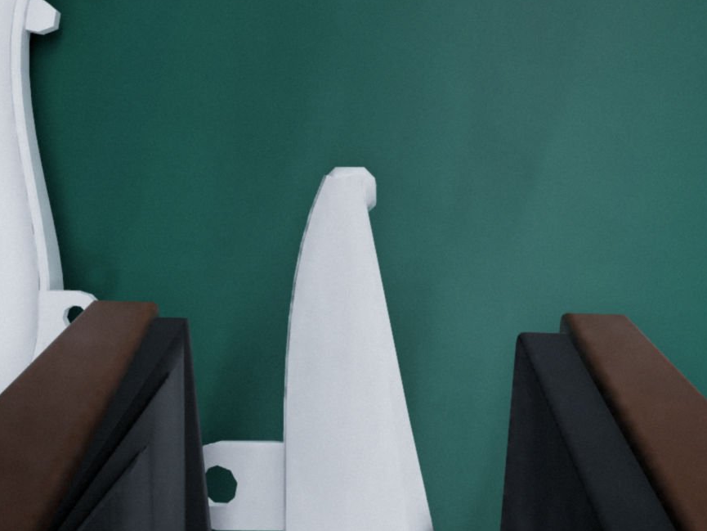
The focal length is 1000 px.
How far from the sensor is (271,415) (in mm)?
124

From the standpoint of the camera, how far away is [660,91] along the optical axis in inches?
4.85

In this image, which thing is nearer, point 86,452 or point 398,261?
point 86,452

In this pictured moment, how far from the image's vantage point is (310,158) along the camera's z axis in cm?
12.4

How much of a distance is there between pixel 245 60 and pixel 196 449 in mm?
71

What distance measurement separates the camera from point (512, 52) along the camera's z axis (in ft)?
0.405

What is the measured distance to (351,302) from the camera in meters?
0.066

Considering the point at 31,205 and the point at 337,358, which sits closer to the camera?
the point at 337,358

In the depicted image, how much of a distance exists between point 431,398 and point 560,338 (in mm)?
64

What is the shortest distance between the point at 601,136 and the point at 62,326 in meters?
0.069

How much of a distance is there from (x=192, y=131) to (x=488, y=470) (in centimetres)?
5.6

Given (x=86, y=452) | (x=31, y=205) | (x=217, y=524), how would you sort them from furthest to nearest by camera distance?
(x=31, y=205), (x=217, y=524), (x=86, y=452)

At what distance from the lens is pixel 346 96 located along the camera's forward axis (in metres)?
0.123

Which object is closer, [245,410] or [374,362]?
[374,362]

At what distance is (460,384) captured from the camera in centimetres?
12.4

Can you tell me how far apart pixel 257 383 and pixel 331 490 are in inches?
2.30

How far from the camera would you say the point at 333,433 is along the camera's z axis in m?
0.066

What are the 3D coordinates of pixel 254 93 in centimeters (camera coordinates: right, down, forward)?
(-1.2, -2.1, 12.3)

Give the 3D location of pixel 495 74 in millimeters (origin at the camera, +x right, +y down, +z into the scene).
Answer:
(18, -24, 123)

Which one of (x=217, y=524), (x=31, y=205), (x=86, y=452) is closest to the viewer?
(x=86, y=452)

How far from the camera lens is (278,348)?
0.406 feet

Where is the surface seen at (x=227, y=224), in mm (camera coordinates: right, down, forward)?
(-16, -5, 124)
